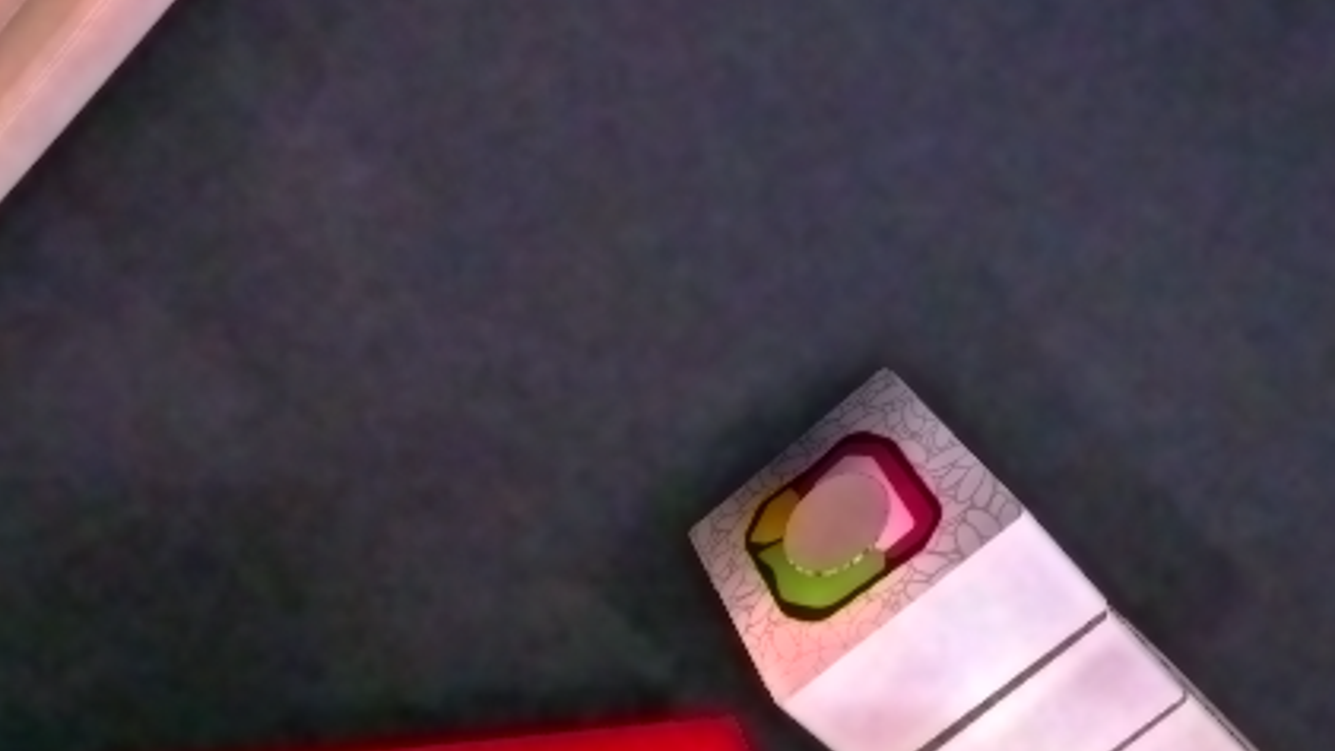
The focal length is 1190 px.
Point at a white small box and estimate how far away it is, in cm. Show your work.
Location: (870, 559)
Opposite edges: (777, 457), (982, 701)
Span in pixels = sqrt((982 - 777)^2 + (701 - 457)^2) = 319 px
Real span: about 4.2 cm
Depth = focal length * real span / span in pixels = 1190 * 4.2 / 319 = 15.7 cm
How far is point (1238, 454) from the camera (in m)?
0.190
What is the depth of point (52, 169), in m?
0.139
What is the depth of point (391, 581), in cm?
17.4
